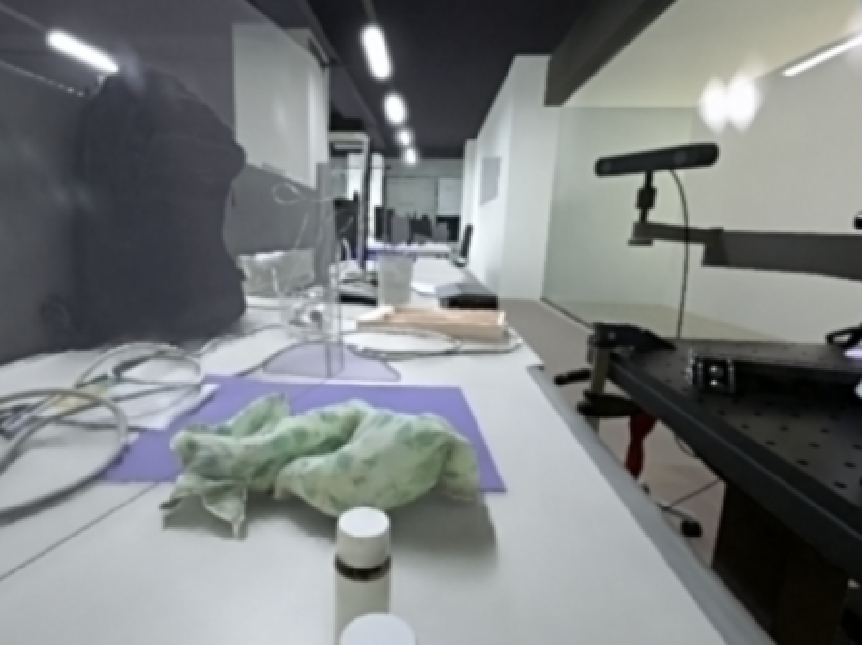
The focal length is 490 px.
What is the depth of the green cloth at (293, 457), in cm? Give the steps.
Actual span ≈ 18.9 cm
Edges: (180, 474), (459, 433)
Span in the image = √((459 − 180)² + (474 − 433)²) = 282 px
Depth = focal length × actual span ÷ span in the image = 490 × 18.9 ÷ 282 = 32.8 cm
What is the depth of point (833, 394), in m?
0.445
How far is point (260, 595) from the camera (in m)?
0.262
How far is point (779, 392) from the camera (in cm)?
46.0
